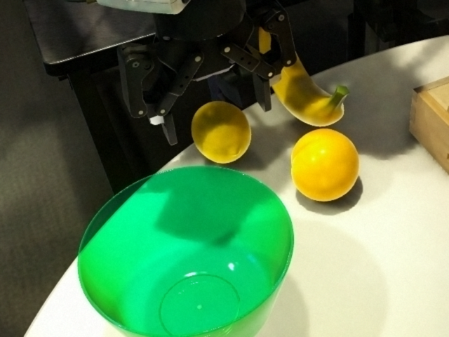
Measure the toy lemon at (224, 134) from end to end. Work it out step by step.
Physical size: about 5.8 cm
Edges: (198, 108), (243, 153)
Size in the image = sqrt((243 - 198)^2 + (153 - 108)^2) = 64 px
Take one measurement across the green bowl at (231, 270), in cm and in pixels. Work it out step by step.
Physical size: about 15.2 cm
Edges: (78, 251), (293, 251)
Size in the image = 293 - 78 = 215 px
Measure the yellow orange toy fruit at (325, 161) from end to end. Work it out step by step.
Physical size: about 6.1 cm
Edges: (325, 128), (325, 200)
Size in the image = 200 - 128 = 72 px
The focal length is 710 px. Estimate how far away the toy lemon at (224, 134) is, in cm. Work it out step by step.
Depth = focal length * physical size / size in the image = 710 * 5.8 / 64 = 64.3 cm
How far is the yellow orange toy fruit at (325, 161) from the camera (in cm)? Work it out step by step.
Depth = focal length * physical size / size in the image = 710 * 6.1 / 72 = 60.2 cm
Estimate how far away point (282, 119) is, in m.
0.698
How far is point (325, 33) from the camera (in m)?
2.036
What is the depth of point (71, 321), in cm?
55.9
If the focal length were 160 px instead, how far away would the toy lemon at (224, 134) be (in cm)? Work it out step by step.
Depth = focal length * physical size / size in the image = 160 * 5.8 / 64 = 14.5 cm
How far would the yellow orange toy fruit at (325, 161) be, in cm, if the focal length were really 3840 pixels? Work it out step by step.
Depth = focal length * physical size / size in the image = 3840 * 6.1 / 72 = 325.3 cm
